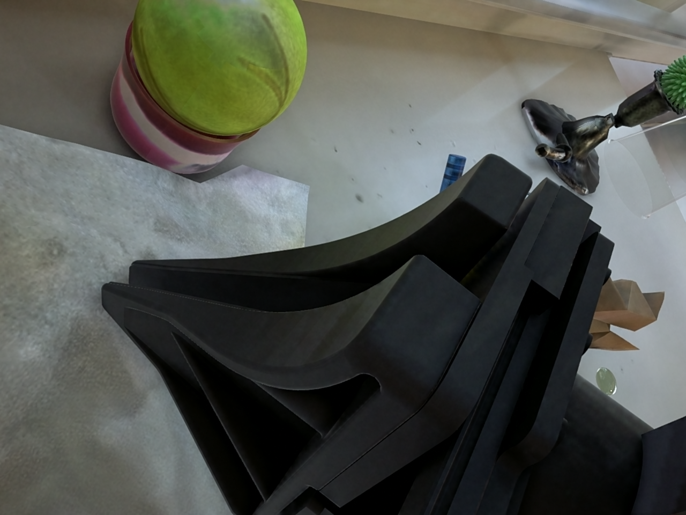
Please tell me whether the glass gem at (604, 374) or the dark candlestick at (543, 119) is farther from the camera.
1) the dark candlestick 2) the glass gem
1
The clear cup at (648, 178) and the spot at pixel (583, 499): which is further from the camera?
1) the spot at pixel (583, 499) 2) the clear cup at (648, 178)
2
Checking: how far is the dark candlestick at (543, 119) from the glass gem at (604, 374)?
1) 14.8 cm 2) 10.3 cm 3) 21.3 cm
3
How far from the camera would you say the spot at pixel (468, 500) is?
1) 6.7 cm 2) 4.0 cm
1
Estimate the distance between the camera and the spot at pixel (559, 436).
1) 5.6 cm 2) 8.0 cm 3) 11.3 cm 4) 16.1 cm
2
